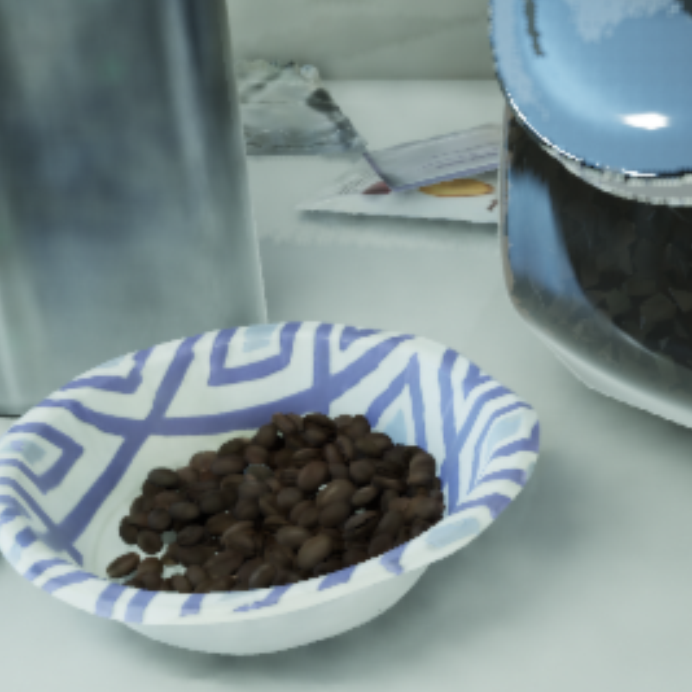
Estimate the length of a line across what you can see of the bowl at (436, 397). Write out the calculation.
True size ≈ 14.4 cm
Edges: (1, 552), (538, 417)
Size in the image = √((538 - 1)² + (552 - 417)²) = 554 px
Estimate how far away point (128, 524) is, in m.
0.399
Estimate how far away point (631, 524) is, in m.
0.379
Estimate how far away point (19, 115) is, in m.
0.427
